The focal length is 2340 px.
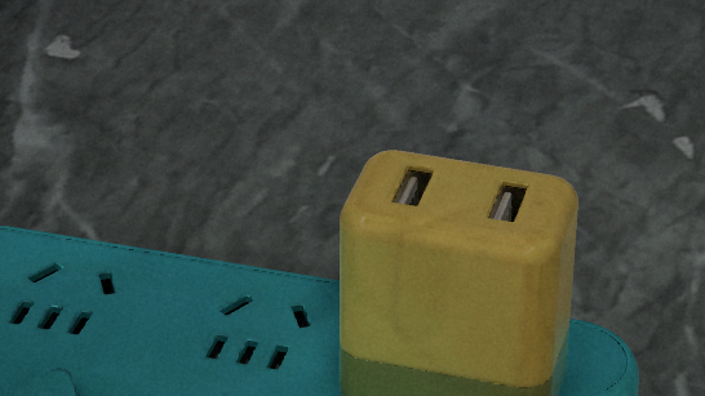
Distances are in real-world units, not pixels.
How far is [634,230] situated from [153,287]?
0.383ft

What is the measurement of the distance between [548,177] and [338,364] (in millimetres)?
60

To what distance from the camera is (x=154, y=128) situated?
56.6 centimetres

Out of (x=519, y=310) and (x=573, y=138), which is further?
(x=573, y=138)

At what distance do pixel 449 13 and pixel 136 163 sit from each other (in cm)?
9.2

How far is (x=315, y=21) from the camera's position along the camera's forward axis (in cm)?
59.2

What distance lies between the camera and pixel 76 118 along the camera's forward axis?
57.0 centimetres

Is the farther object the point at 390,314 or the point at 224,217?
the point at 224,217

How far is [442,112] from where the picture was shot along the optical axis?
1.852 ft

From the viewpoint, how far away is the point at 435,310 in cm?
42.9

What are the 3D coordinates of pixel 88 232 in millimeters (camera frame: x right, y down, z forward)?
(-61, 8, 542)

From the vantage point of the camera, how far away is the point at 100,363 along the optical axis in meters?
0.462

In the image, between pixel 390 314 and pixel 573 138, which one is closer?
pixel 390 314

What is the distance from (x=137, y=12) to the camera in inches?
23.55

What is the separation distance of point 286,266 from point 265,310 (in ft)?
0.180

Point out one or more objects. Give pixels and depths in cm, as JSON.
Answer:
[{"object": "yellow plug", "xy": [409, 341], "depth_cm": 43.5}]

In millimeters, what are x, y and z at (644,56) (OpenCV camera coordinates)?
(72, -35, 575)

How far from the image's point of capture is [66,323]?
47.3 cm
